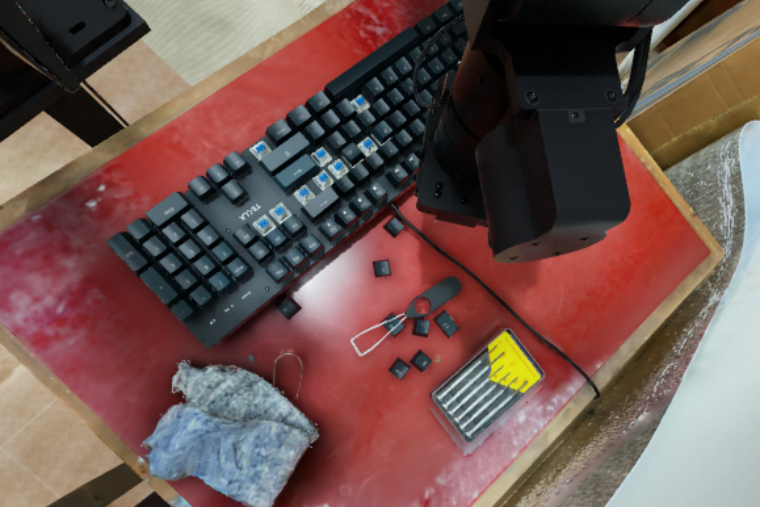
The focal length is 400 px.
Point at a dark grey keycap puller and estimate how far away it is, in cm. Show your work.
Location: (435, 296)
Opposite edges: (401, 319), (459, 280)
Size in pixels = sqrt((459 - 401)^2 + (319 - 280)^2) = 70 px
Actual size: about 7.8 cm
Depth = focal length * actual size / size in pixels = 400 * 7.8 / 70 = 44.6 cm
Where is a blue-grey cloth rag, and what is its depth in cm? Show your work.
Location: (225, 426)
Opposite edges: (168, 409), (296, 465)
Size in pixels = sqrt((296 - 168)^2 + (465 - 409)^2) = 140 px
Actual size: about 12.1 cm
Depth = focal length * actual size / size in pixels = 400 * 12.1 / 140 = 34.6 cm
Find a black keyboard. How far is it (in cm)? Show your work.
Location: (272, 241)
Opposite edges: (284, 120), (362, 227)
Size in pixels = sqrt((362 - 284)^2 + (227 - 120)^2) = 132 px
Actual size: about 13.1 cm
Depth = focal length * actual size / size in pixels = 400 * 13.1 / 132 = 39.7 cm
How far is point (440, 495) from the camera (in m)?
0.43
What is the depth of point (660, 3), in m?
0.15
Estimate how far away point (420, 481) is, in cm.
42.9
